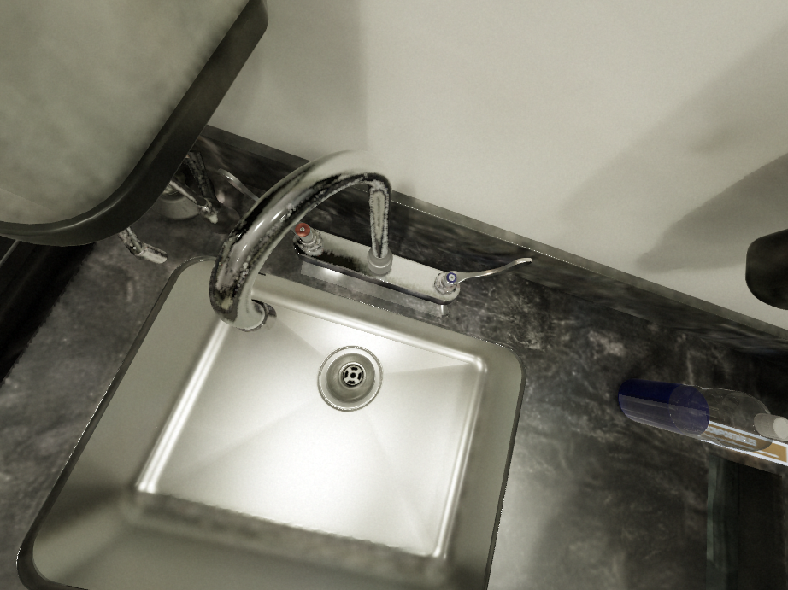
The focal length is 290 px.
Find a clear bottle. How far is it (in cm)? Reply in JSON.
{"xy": [685, 413], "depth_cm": 35.4}
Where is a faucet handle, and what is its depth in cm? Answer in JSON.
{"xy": [450, 276], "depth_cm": 38.7}
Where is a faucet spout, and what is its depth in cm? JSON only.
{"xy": [226, 287], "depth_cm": 14.2}
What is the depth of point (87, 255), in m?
0.376
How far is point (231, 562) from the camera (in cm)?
40.1
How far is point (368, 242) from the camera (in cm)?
44.6
